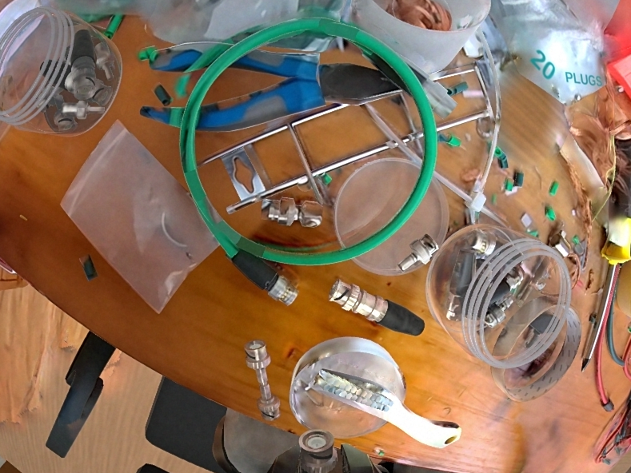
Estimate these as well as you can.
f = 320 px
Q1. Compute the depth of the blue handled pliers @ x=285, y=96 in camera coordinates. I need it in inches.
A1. 5.5 in

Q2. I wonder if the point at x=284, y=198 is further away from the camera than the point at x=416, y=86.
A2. Yes

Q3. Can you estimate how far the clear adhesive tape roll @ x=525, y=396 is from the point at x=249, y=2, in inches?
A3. 12.5 in

